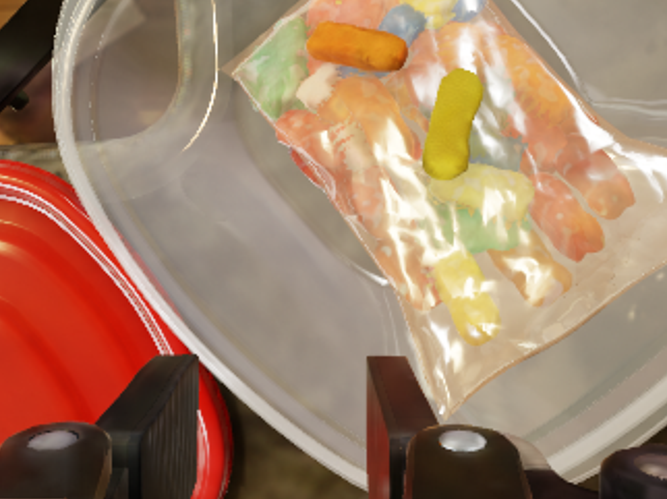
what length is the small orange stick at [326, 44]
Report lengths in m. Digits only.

0.029

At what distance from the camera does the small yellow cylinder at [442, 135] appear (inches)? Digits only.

7.7

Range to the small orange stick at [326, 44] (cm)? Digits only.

21.1

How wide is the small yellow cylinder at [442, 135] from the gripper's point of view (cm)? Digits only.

1.1

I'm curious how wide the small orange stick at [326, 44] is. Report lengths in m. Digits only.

0.012

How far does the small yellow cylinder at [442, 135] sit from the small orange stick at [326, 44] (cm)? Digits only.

4.3

